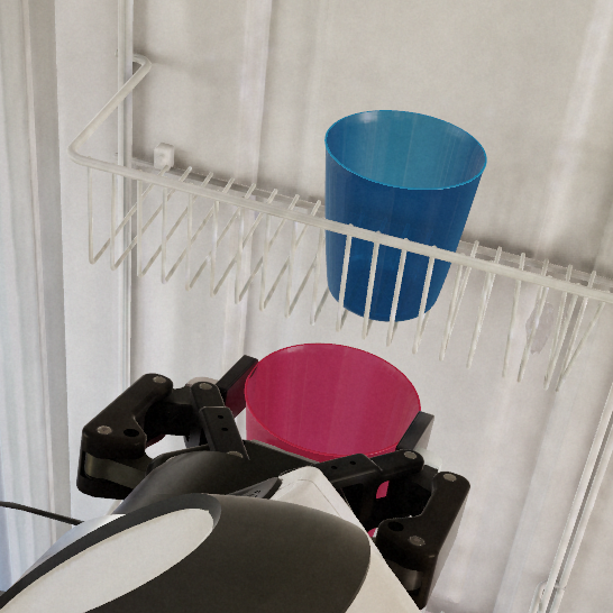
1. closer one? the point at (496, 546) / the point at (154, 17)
The point at (154, 17) is closest.
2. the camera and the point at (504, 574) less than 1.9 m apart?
Yes
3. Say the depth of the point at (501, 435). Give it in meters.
It's about 0.76 m away.
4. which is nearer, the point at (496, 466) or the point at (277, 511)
That's the point at (277, 511).
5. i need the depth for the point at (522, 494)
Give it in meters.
Depth: 0.79 m.
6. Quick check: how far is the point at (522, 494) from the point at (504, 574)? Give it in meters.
Estimated: 0.08 m.
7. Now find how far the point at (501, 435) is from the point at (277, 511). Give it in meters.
Roughly 0.53 m in a straight line.
